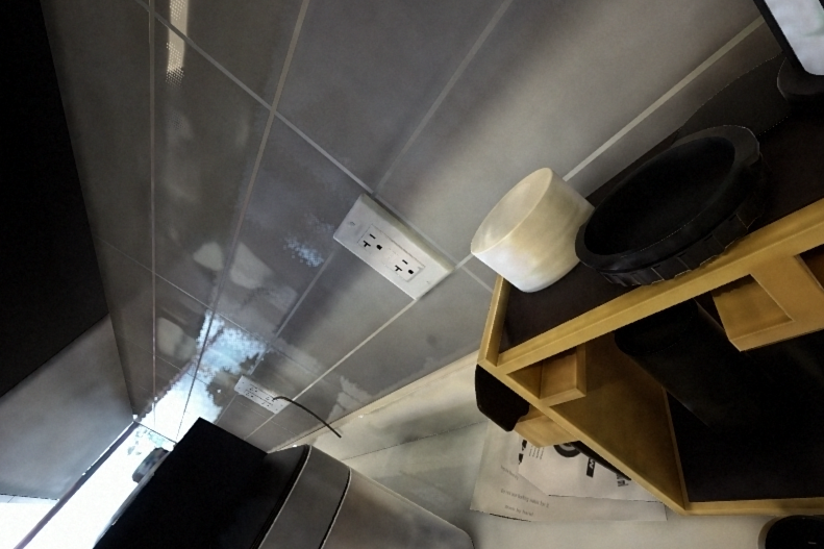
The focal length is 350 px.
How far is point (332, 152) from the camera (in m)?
0.30
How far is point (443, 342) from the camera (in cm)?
43.3
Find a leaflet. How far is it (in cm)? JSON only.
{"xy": [492, 490], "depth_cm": 40.3}
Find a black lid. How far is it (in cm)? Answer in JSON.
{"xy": [728, 190], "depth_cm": 11.1}
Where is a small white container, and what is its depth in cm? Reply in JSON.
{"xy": [545, 223], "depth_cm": 17.7}
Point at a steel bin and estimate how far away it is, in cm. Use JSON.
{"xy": [303, 520], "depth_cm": 29.3}
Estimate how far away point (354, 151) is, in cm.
28.8
